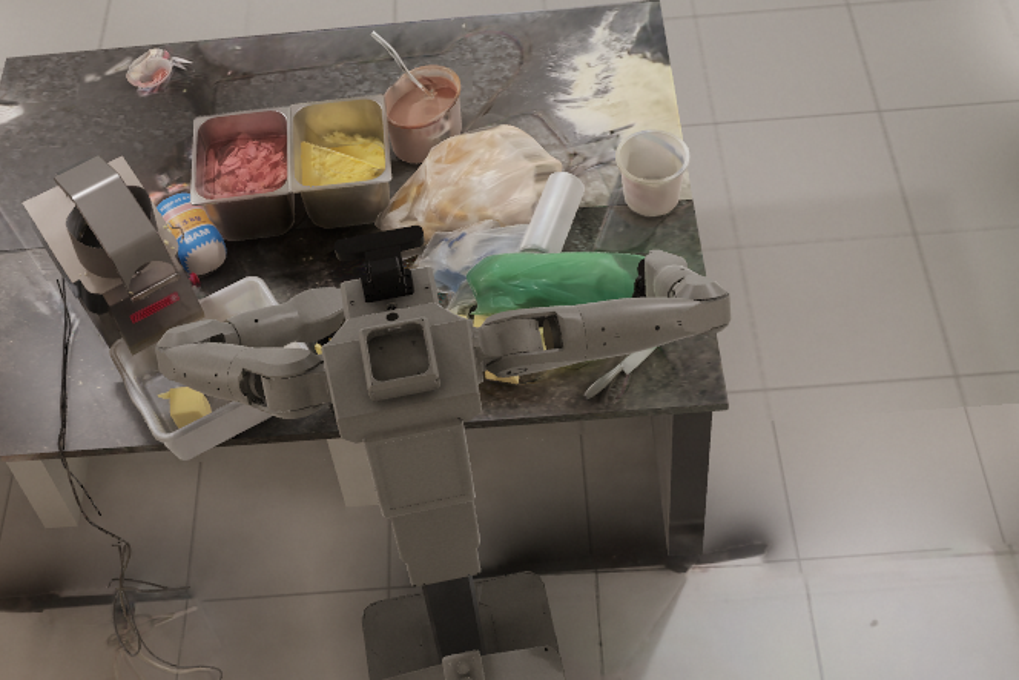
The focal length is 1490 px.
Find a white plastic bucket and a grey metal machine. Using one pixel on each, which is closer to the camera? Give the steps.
White plastic bucket: at (663, 168), depth ≈ 407.1 cm
Grey metal machine: at (106, 200), depth ≈ 341.3 cm
Compare the depths: 341.3 < 407.1
Closer to the camera: grey metal machine
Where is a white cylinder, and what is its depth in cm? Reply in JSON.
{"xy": [559, 211], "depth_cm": 391.5}
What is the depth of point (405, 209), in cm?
398.5
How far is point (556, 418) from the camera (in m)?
3.62
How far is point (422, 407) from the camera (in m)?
2.66
